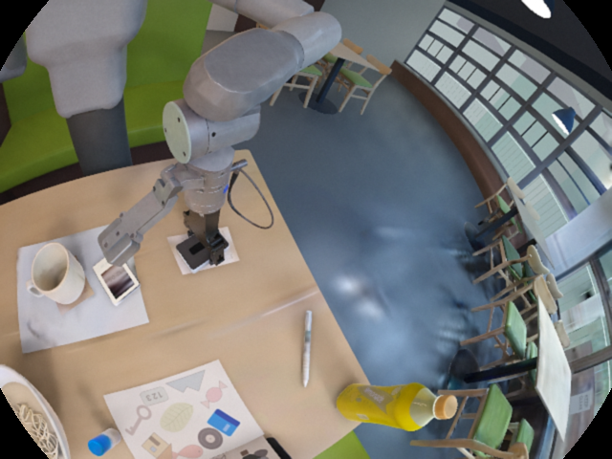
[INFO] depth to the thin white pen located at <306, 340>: 39.3 centimeters
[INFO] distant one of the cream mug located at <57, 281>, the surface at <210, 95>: the cream mug located at <57, 281>
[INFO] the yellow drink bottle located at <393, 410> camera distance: 23.0 centimeters
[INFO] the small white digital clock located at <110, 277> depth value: 30.5 centimeters
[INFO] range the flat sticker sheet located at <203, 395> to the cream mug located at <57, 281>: 32.9 centimeters
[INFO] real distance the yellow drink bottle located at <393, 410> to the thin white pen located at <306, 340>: 20.2 centimeters
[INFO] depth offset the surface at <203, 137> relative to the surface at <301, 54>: -7.5 centimeters
